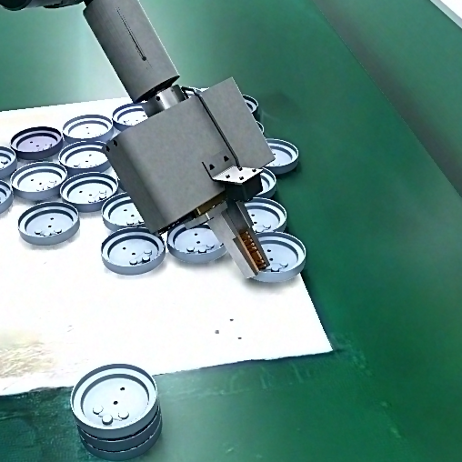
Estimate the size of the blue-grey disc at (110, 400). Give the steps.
Real span ≈ 6.6 cm
Edges: (70, 400), (158, 400)
Apparent span = 158 - 70 = 88 px
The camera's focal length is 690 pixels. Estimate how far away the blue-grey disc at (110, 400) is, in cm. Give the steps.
Distance from the camera = focal length * real span / apparent span = 690 * 6.6 / 88 = 51.8 cm
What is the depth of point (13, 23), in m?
1.173
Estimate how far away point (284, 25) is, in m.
1.114
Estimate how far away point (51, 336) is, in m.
0.607
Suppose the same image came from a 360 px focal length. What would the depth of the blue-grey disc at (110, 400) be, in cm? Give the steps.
Distance from the camera = focal length * real span / apparent span = 360 * 6.6 / 88 = 27.0 cm
